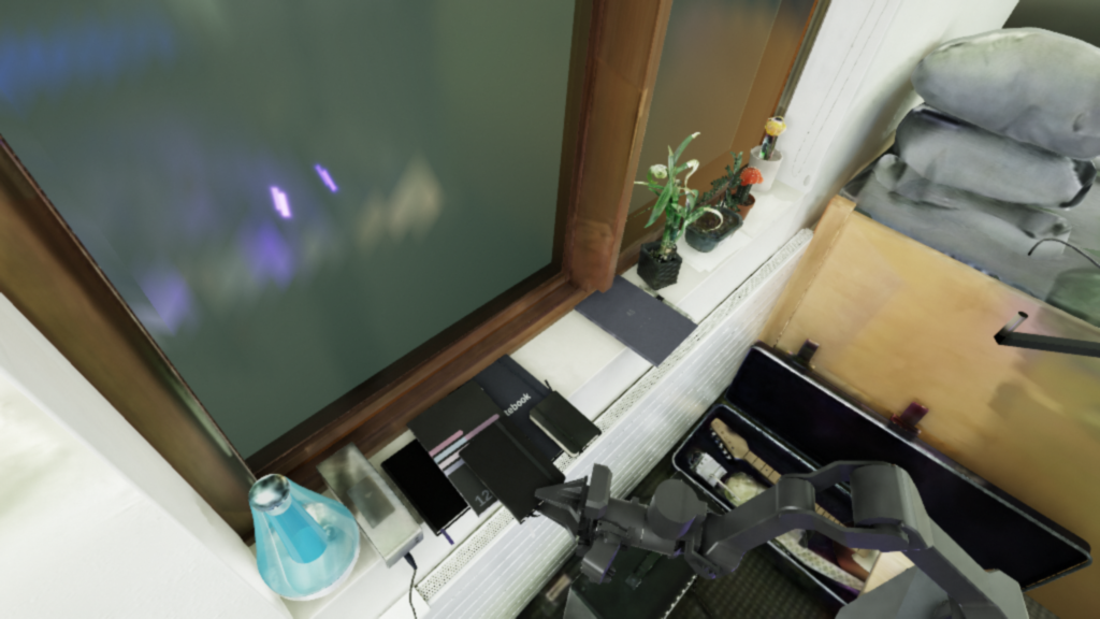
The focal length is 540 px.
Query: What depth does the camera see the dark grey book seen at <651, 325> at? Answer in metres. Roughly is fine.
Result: 1.06 meters
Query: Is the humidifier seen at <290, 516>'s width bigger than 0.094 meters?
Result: yes
